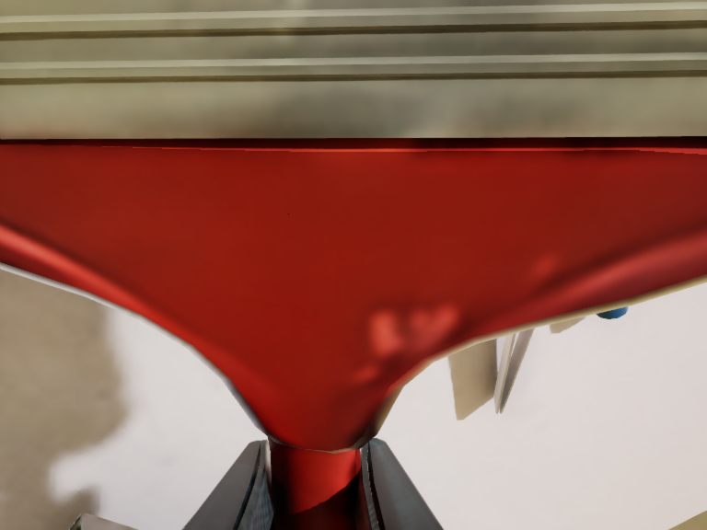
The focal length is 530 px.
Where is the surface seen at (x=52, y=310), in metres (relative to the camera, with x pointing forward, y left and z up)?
(0.162, 0.092, -0.014)

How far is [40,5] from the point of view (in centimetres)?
4.5

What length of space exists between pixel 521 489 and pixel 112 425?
0.528 ft

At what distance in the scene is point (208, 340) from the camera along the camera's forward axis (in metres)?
0.07

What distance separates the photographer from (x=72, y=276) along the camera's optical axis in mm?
62

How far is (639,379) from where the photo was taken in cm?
18.9

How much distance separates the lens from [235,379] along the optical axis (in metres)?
0.07

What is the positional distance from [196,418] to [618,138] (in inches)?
6.86

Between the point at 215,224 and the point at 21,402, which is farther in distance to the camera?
the point at 21,402

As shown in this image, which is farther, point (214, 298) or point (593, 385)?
point (593, 385)

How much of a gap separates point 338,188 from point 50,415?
0.585ft

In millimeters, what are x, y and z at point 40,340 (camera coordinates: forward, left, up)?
(168, 99, -24)

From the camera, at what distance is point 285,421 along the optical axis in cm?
7.3

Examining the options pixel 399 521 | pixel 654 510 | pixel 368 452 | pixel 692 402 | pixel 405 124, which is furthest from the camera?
pixel 654 510

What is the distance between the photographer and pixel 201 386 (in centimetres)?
18.1

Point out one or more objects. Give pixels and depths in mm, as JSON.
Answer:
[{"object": "metal tweezers", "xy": [503, 392], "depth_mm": 181}]

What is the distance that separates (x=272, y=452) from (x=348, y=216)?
0.04 meters

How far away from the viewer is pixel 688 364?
18.6 centimetres
